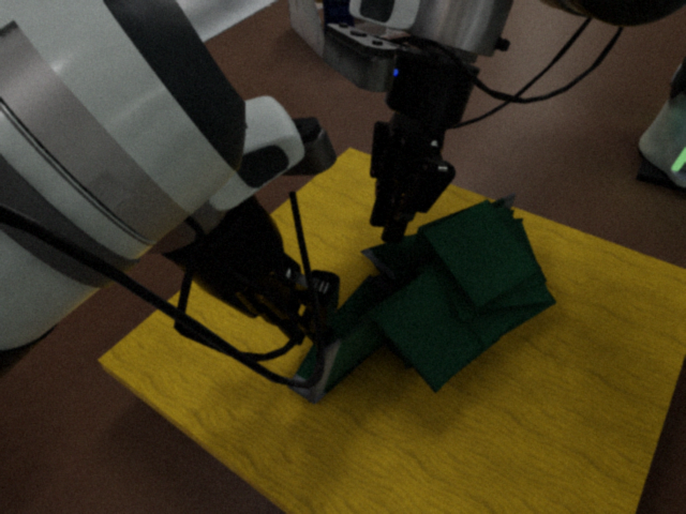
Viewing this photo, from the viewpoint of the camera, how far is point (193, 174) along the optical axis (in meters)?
0.20

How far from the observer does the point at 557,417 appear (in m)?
0.45

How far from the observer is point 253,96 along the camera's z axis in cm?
100.8

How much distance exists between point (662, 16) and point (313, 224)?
0.40m

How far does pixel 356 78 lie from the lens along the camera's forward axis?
41.1cm

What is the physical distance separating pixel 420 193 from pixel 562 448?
24.3 centimetres

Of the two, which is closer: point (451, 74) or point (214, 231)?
point (214, 231)

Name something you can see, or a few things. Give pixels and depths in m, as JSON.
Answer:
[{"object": "polo shirt", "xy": [467, 263], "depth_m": 0.456}]

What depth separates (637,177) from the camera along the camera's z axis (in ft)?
2.53

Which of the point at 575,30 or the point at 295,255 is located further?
the point at 575,30

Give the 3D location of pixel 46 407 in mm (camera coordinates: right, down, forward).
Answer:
(-315, 160, 557)

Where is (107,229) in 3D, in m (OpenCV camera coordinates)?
(-0.087, -0.010, 0.192)

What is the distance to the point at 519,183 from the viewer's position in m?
0.78

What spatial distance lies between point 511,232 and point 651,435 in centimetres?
20.1

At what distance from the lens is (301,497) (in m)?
0.41

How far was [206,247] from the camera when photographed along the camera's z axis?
33.5cm

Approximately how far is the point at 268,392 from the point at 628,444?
30.5 centimetres

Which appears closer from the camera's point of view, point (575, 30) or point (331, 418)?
point (331, 418)
